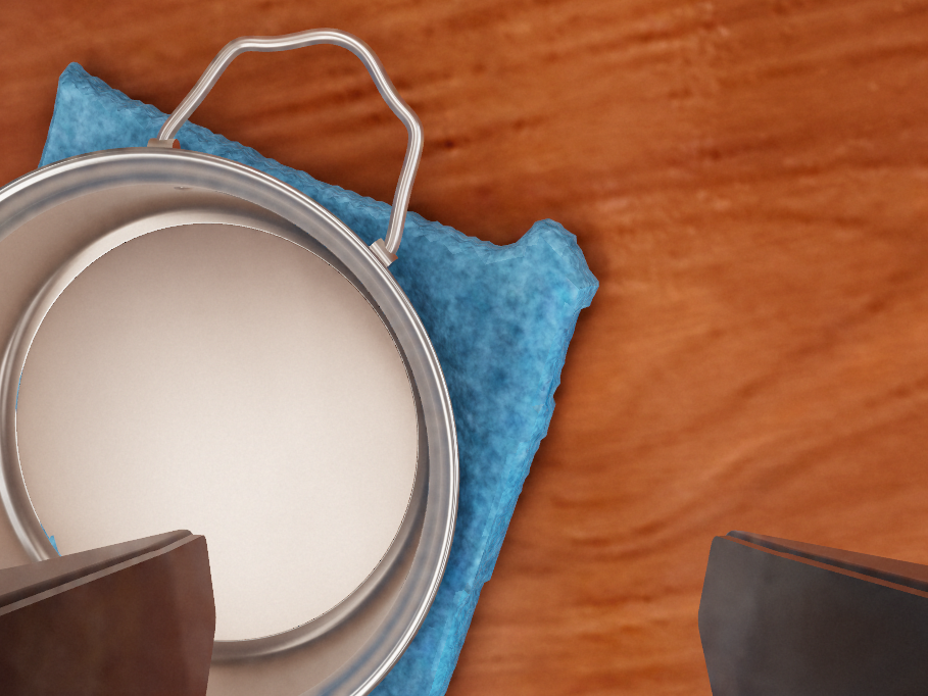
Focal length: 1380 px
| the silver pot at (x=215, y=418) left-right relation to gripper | left |
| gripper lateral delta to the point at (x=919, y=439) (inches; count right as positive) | +3 |
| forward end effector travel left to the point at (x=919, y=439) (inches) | 3 |
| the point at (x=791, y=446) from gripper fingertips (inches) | 5 |
